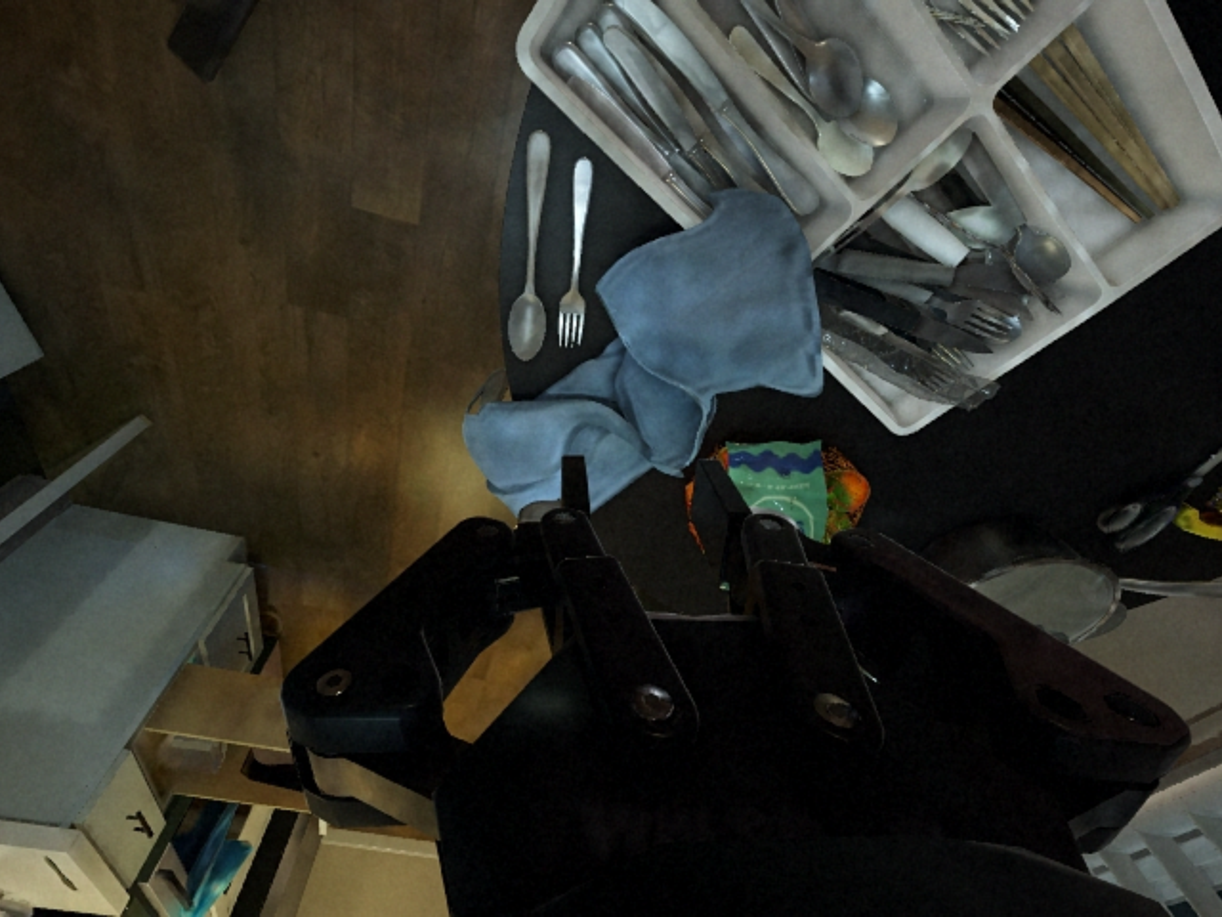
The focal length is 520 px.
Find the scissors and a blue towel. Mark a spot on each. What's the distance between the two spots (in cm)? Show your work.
Scissors: pixel (1135, 532), depth ≈ 63.4 cm
Blue towel: pixel (703, 291), depth ≈ 43.7 cm
Gap across the image ≈ 62.6 cm
Depth gap = 63.4 - 43.7 = 19.7 cm
Total distance = √(gap across the image² + depth gap²) = √(62.6² + 19.7²) = 65.6 cm
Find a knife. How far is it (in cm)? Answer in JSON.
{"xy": [896, 316], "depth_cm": 46.9}
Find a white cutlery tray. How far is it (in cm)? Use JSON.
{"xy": [1175, 104], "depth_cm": 37.6}
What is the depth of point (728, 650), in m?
0.090
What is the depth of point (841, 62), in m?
0.375
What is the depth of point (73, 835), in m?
1.076
